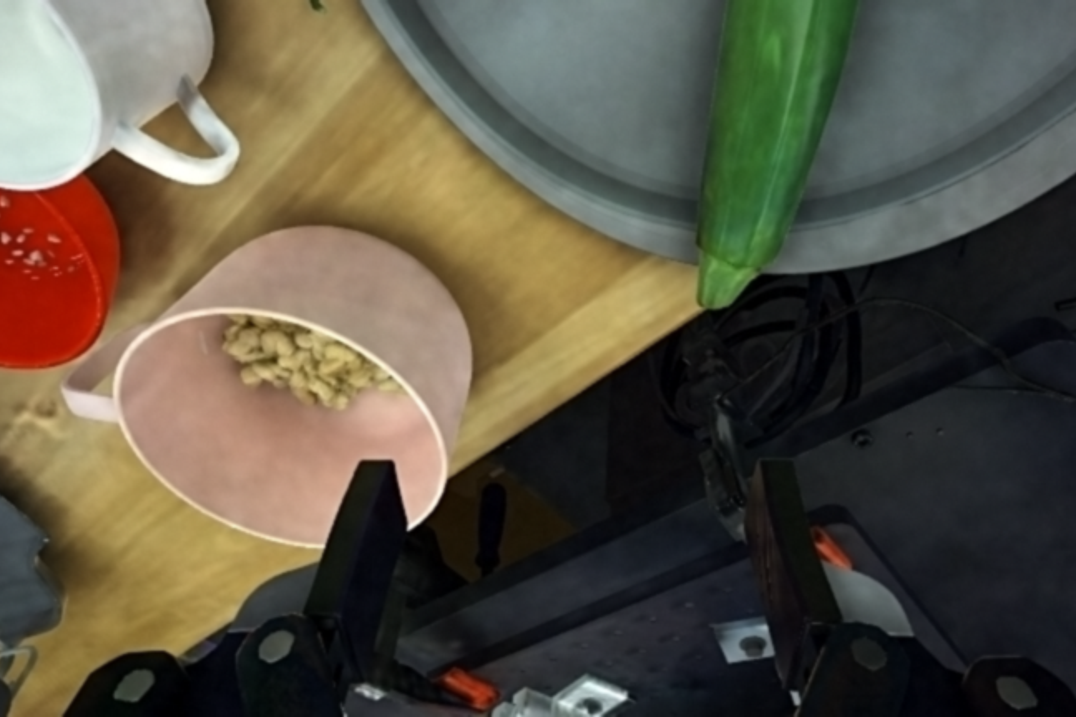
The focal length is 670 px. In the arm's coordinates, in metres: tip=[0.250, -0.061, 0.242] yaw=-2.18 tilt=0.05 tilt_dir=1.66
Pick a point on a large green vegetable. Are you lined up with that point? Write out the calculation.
Large green vegetable: at (776, 138)
Spot straight below the gripper: (595, 190)
Offset right in the picture ≈ 0.061 m
Offset up in the picture ≈ 0.034 m
Picture right, in the arm's axes = (cos(yaw), sin(yaw)) = (cos(-2.18), sin(-2.18)) = (-0.572, -0.820)
Picture up, in the arm's axes = (-sin(yaw), cos(yaw)) = (0.820, -0.572)
Move = offset right × picture right + offset up × picture up = 0.061 × (-0.572, -0.820) + 0.034 × (0.820, -0.572) = (-0.007, -0.069) m
Goal = tip + move = (0.250, -0.061) + (-0.007, -0.069) = (0.243, -0.130) m
Distance to move = √((-0.007)² + (-0.069)²) = 0.069 m
Lined up (within 0.02 m)? 0.069 ≥ 0.02, so no
